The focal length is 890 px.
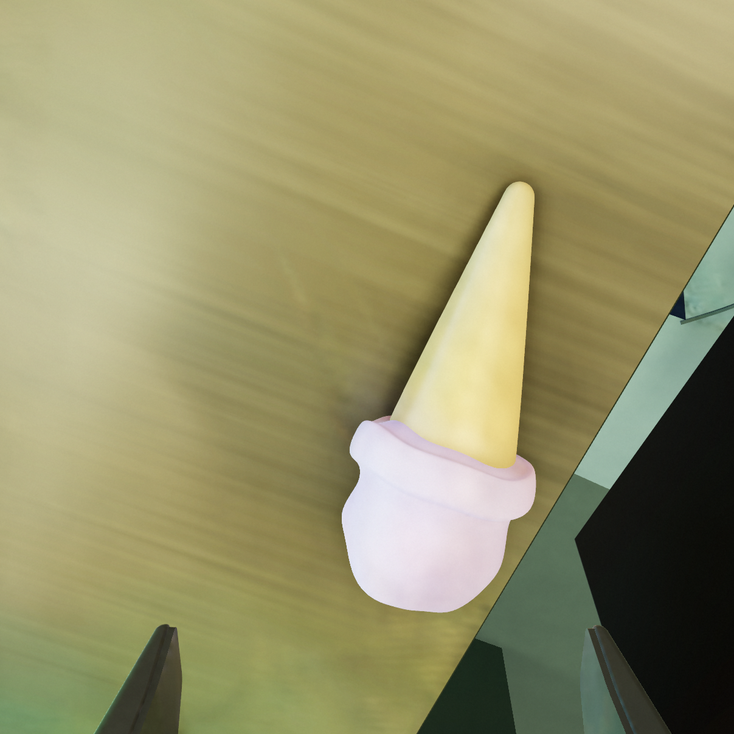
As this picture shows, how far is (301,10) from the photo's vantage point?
0.17 meters

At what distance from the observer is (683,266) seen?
19.1 centimetres

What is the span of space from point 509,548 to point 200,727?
4.11 inches

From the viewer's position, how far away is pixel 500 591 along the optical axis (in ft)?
0.75

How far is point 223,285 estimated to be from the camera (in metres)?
0.20

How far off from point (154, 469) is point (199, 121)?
0.278ft

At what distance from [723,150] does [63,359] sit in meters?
0.15

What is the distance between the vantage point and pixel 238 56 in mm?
175

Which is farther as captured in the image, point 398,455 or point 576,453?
point 576,453

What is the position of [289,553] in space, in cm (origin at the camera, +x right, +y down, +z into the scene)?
(-2.0, 4.7, 22.6)

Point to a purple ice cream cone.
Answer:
[436,453]

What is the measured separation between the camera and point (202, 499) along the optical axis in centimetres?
22.0

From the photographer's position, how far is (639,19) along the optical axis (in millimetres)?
170

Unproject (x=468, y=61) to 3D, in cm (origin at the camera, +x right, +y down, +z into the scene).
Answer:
(2.0, -6.0, 17.4)

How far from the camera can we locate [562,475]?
0.21 m

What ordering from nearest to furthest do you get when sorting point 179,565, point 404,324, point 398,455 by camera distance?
point 398,455 → point 404,324 → point 179,565

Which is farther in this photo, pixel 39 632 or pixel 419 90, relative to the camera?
pixel 39 632

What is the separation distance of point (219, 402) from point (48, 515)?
0.06m
